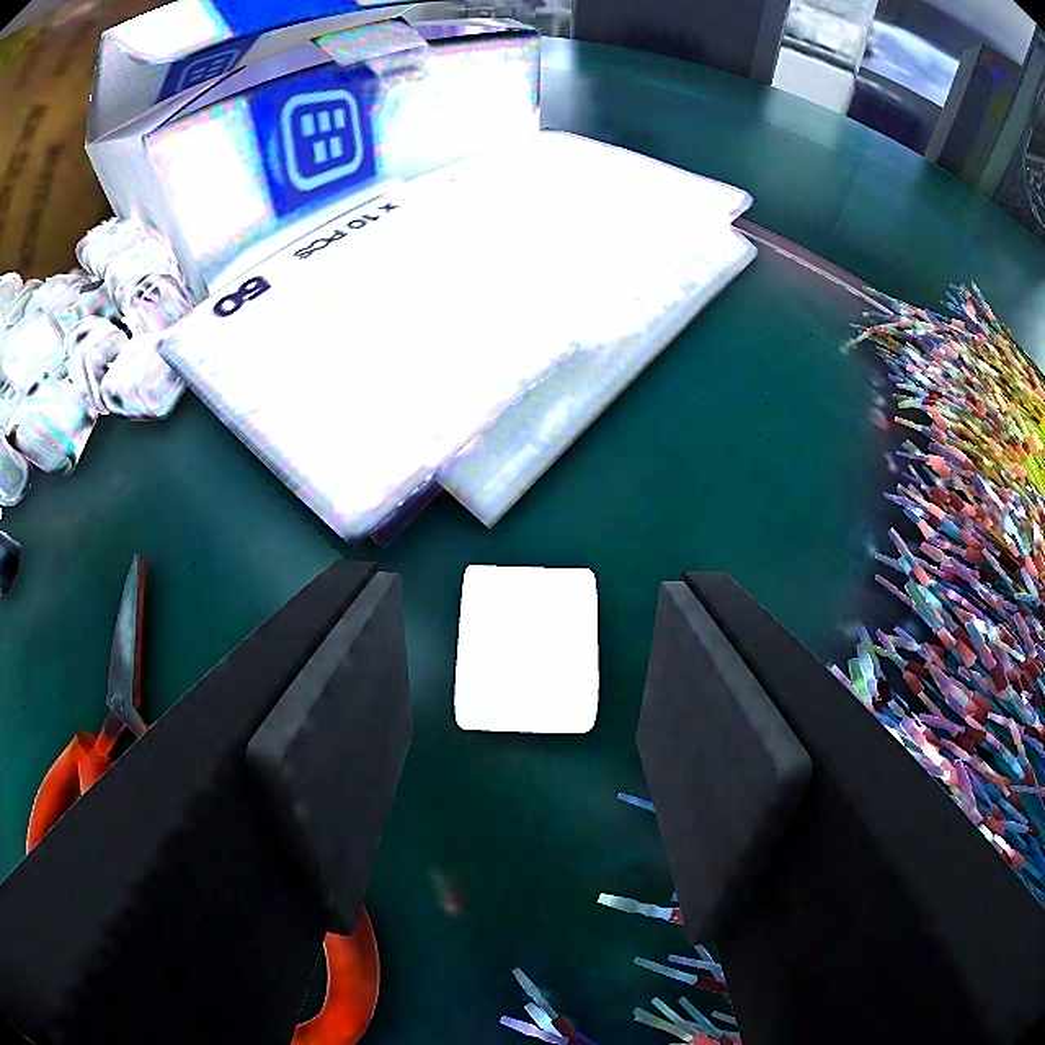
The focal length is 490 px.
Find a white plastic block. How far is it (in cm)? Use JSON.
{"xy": [538, 673], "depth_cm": 7.6}
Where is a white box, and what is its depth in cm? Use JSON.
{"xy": [271, 160], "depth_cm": 11.6}
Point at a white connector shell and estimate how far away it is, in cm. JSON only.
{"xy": [131, 392], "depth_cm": 11.0}
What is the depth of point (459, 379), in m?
0.107
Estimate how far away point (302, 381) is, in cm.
10.7
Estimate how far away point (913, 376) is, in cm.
12.6
